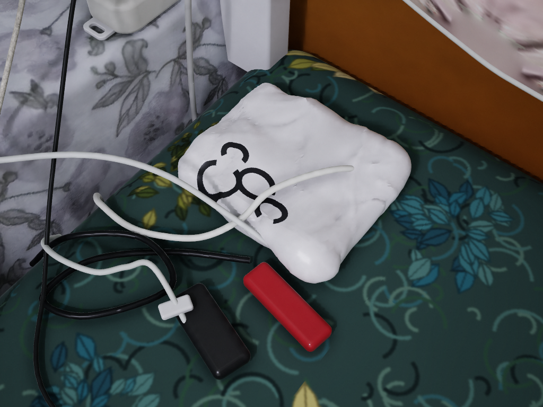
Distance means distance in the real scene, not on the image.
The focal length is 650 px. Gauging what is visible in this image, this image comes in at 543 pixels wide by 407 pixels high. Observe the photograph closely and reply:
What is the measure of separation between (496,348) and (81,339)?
0.914 ft

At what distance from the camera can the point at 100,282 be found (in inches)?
18.06

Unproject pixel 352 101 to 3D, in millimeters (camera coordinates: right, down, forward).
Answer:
(69, -87, 552)

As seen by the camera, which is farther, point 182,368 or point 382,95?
point 382,95

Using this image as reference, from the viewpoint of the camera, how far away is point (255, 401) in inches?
16.33

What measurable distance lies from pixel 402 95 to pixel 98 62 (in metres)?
0.27

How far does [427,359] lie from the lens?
0.43 meters

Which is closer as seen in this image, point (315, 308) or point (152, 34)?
point (315, 308)

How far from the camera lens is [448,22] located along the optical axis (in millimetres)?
409

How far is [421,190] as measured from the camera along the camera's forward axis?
0.50 m

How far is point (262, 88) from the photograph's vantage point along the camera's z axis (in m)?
0.52

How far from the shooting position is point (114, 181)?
58.1 cm

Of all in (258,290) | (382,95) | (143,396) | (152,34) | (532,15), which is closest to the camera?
(532,15)

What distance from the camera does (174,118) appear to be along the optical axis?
0.59 m

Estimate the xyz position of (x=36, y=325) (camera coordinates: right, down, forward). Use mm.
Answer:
(-157, 81, 435)

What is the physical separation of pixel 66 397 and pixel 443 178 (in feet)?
1.04

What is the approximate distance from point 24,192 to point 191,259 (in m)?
0.14
